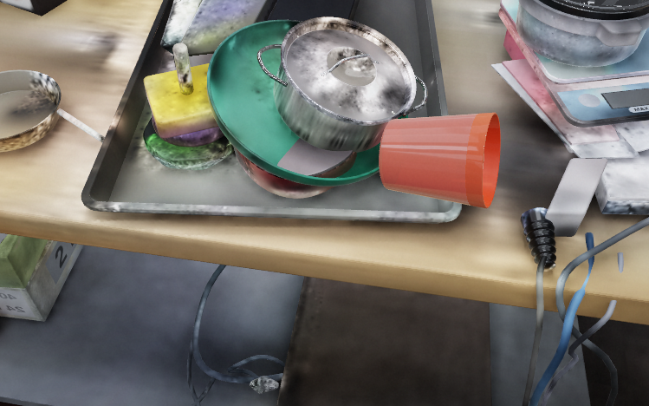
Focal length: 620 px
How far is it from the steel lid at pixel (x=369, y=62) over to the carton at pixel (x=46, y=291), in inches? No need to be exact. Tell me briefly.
37 in
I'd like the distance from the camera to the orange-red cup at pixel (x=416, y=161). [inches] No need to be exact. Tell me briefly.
19 in, roughly.
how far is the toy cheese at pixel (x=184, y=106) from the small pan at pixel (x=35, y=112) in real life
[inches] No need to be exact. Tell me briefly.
roughly 7 in
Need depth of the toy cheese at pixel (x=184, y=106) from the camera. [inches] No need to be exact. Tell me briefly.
About 21 in.
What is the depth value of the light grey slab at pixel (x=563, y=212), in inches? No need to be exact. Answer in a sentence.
The depth is 19 in.
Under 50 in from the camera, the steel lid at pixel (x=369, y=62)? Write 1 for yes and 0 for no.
1
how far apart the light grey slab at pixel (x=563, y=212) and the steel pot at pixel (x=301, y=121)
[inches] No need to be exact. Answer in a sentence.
It comes to 9 in.
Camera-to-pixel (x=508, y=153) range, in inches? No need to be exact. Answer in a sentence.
The camera is 23 in from pixel (x=508, y=153).
